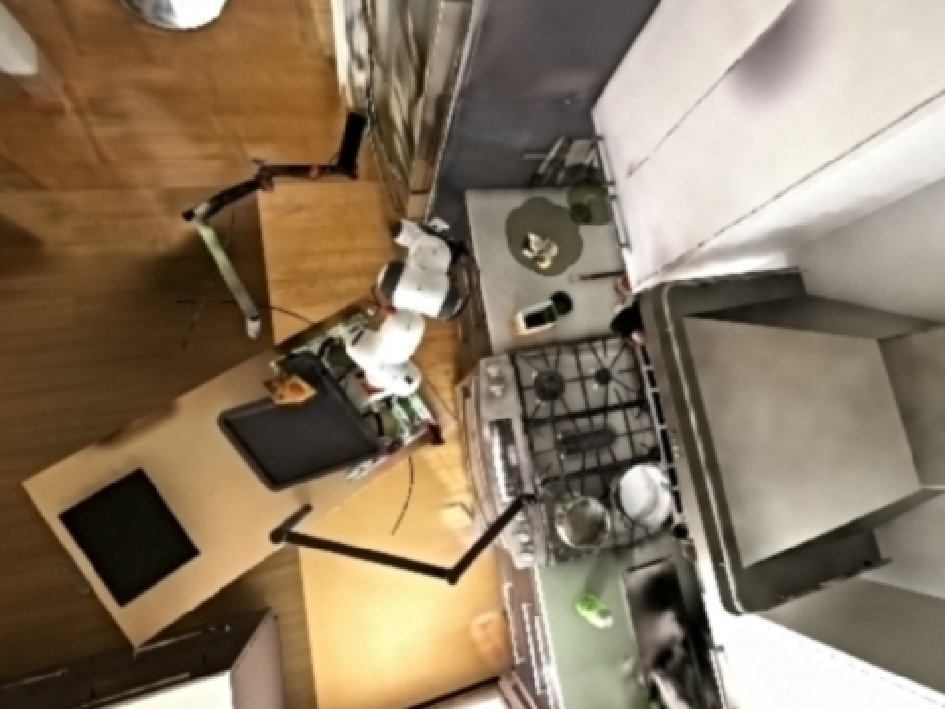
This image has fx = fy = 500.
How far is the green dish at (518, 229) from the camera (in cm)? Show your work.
Physical span: about 29.5 cm
Edges: (517, 208), (571, 263)
Span in the image = sqrt((571 - 517)^2 + (263 - 208)^2) = 77 px
Distance from the camera = focal length * physical span / span in the image = 500 * 29.5 / 77 = 191.6 cm
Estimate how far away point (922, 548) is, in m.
1.129
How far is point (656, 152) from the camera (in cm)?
132.2
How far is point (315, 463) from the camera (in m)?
1.635
